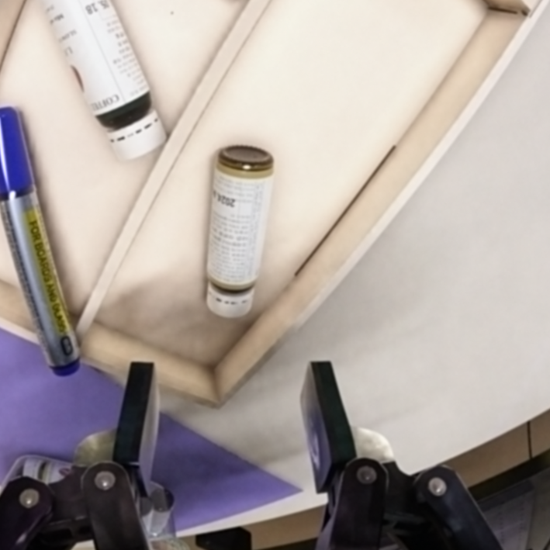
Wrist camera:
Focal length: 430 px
Q1. Quick one: depth of the white bottle located at (233, 198)? Roughly is fine.
A1. 16 centimetres

Q2. The marker located at (50, 300) vs the spot at pixel (427, 368), which is nearer the lens?
A2. the marker located at (50, 300)

Q3. Depth estimate for the spot at pixel (308, 378), please. Roughly is fine.
A3. 13 centimetres

Q4. What's the camera's distance to the spot at pixel (196, 293)? Roughly is fine.
A4. 22 centimetres

